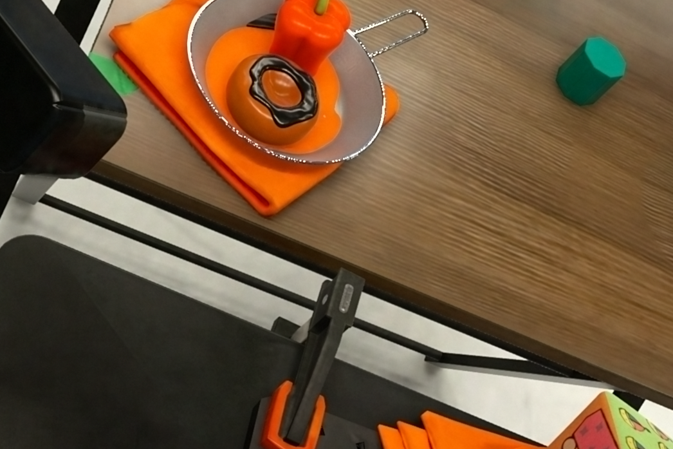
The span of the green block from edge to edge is 5.5 cm.
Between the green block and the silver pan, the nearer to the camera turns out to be the silver pan.
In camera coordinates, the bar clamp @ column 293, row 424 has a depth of 60.7 cm.
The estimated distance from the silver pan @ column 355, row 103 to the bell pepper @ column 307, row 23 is 7.4 cm.
